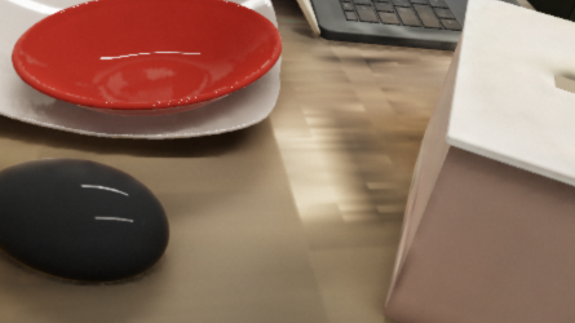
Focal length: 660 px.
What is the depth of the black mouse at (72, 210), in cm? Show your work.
Real size ≈ 5.9 cm
Edges: (59, 278), (83, 159)
Apparent size = √((83 - 59)² + (278 - 159)²) = 121 px
Depth = focal length × real size / apparent size = 660 × 5.9 / 121 = 32.2 cm
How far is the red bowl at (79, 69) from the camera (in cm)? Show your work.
Real size ≈ 16.5 cm
Edges: (11, 54), (280, 54)
Apparent size = 280 - 11 = 269 px
Depth = focal length × real size / apparent size = 660 × 16.5 / 269 = 40.5 cm
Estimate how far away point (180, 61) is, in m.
0.47
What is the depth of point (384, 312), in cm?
32.6
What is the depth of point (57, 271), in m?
0.31
